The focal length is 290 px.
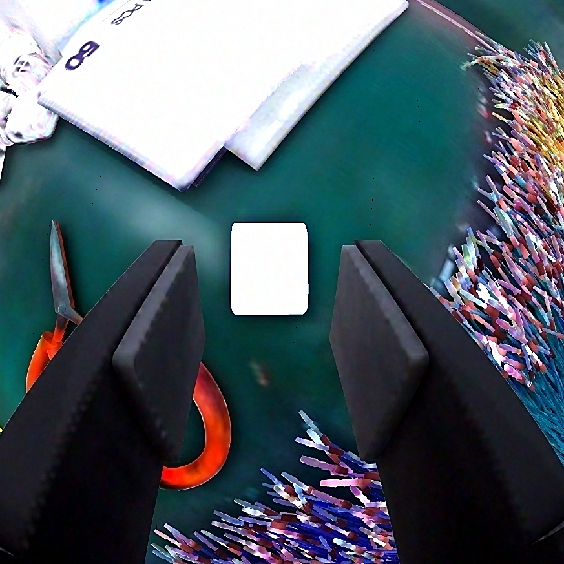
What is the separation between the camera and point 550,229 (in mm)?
93

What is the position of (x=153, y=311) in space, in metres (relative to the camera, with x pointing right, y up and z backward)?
(-0.018, -0.004, -0.039)

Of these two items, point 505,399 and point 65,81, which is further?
point 65,81

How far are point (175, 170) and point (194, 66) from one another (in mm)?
48

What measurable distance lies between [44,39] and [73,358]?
16.8 cm

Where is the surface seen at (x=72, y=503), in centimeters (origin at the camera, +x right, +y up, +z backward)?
(-1.9, -2.1, -1.7)

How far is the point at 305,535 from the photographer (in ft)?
0.270

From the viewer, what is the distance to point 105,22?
0.089 metres

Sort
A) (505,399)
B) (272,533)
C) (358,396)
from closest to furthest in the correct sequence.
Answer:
(505,399), (358,396), (272,533)

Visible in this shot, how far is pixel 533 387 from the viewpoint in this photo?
8.6cm

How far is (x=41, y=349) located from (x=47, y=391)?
3.94 inches

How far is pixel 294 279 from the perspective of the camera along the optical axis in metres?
0.084

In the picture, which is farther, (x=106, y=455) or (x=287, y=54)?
(x=287, y=54)

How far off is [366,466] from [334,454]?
0.013 m

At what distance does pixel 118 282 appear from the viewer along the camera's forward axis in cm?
4.4

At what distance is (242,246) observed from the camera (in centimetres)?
8.6

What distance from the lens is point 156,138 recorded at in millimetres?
86
